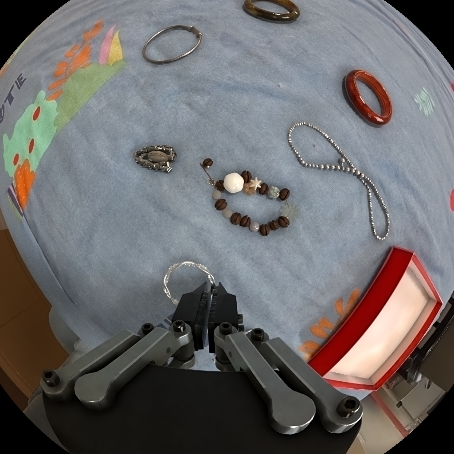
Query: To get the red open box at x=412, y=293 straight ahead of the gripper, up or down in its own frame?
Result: In the gripper's own frame, the vertical direction toward the red open box at x=412, y=293 is down.
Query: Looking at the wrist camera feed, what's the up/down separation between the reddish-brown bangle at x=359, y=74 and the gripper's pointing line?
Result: That's 22.6 cm up, gripper frame.
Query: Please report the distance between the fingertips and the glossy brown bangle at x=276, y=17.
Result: Around 31.1 cm, I'd say.
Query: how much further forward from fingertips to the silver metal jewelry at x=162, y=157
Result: Close to 3.5 cm.
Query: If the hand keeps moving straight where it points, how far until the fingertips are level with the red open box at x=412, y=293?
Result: 4.0 cm along the approach axis.
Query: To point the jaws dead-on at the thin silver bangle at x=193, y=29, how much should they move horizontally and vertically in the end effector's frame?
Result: Just 2.9 cm to the left and 27.2 cm up.
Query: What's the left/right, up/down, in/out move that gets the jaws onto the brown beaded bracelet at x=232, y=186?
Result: The move is 1.5 cm to the right, 7.4 cm up and 2.7 cm forward.
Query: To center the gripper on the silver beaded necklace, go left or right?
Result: Right.
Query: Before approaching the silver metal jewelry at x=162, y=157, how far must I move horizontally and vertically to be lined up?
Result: 4.8 cm to the left and 10.3 cm up.
